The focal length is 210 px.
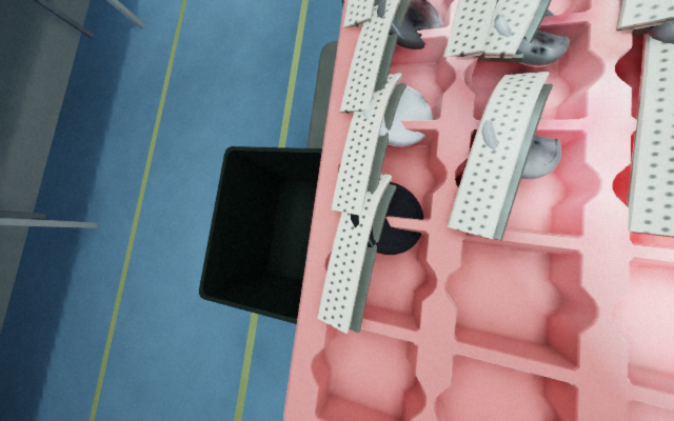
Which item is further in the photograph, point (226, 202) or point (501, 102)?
point (226, 202)

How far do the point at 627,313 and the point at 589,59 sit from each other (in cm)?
15.0

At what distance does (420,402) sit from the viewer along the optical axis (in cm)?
12.4

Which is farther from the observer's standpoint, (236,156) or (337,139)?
(236,156)

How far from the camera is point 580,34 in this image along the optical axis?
0.13 metres

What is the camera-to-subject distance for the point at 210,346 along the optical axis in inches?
46.90

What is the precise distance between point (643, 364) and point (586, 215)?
9.0cm

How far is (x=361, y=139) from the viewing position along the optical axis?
0.14 metres

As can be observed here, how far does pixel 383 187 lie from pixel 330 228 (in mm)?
46

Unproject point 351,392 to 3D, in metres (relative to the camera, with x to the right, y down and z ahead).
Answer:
(0.010, 0.132, 0.151)

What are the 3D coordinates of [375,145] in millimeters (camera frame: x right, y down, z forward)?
(25, -42, 136)

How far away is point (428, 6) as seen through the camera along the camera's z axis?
0.16 m

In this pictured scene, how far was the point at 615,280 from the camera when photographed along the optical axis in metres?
0.11

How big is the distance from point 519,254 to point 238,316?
4.462 feet

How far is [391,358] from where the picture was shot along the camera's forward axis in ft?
0.48

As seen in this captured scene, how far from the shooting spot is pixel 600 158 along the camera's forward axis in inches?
4.46

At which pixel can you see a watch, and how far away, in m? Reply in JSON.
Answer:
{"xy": [365, 171], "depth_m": 0.135}

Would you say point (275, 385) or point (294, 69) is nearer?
point (275, 385)
